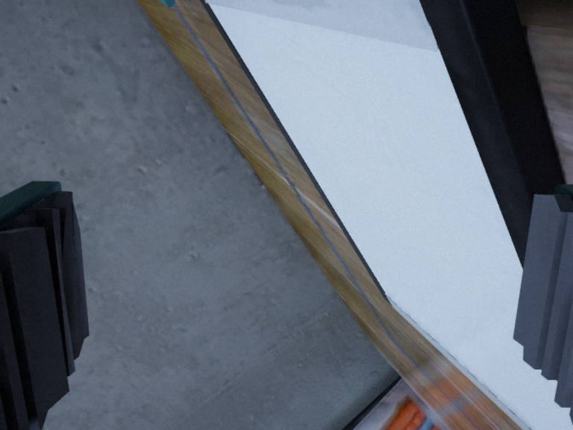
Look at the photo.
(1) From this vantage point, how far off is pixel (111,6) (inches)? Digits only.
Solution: 24.2
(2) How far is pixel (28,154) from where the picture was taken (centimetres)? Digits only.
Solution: 64.3
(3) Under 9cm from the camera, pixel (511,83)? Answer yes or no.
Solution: No.
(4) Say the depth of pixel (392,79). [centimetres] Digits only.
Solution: 15.2
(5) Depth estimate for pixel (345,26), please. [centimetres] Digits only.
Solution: 15.4
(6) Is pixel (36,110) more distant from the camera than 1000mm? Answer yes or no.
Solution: No.
